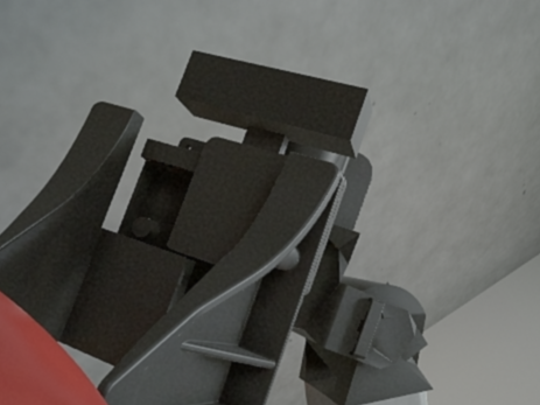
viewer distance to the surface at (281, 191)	20.7 centimeters
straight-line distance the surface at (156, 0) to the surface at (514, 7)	55.0 centimeters
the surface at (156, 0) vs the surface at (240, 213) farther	the surface at (156, 0)
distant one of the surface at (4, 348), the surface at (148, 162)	the surface at (148, 162)
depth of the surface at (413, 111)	83.9 centimeters
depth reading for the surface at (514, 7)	83.7 centimeters
